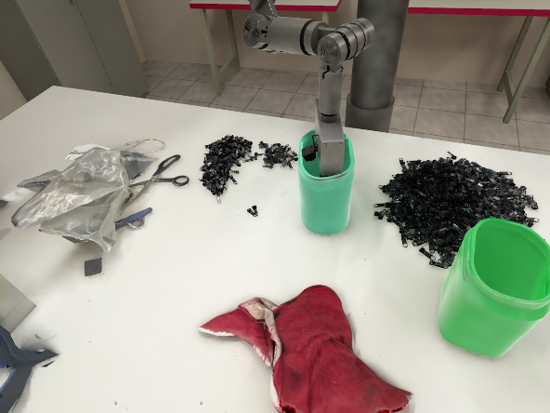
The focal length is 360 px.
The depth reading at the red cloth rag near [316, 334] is 25in.
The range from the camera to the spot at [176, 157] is 42in.
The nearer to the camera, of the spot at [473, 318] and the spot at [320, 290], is the spot at [473, 318].
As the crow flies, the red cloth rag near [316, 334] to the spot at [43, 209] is 24in.
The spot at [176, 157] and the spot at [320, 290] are 24in apart.
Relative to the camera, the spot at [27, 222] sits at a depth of 28in.
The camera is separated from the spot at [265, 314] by 27in.
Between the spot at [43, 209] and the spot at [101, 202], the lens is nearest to the spot at [43, 209].
